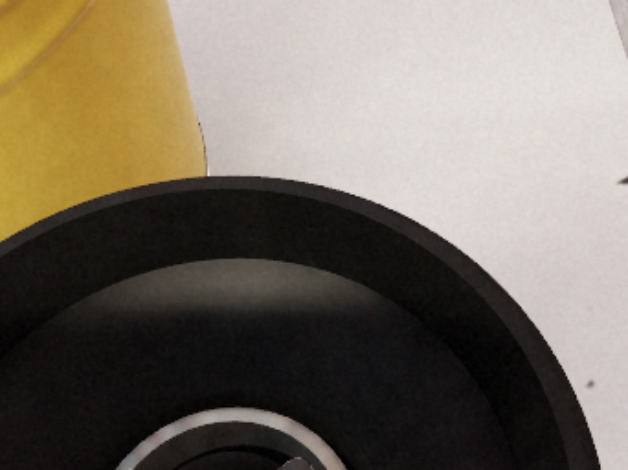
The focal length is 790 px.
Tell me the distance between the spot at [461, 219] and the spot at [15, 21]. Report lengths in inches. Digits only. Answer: 5.7
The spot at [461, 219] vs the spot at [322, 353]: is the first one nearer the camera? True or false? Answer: false
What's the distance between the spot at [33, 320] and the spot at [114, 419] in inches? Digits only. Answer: 0.5
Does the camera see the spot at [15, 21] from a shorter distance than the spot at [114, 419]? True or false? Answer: false
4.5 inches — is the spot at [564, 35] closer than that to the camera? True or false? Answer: false
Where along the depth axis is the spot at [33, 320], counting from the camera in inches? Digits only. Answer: 3.0
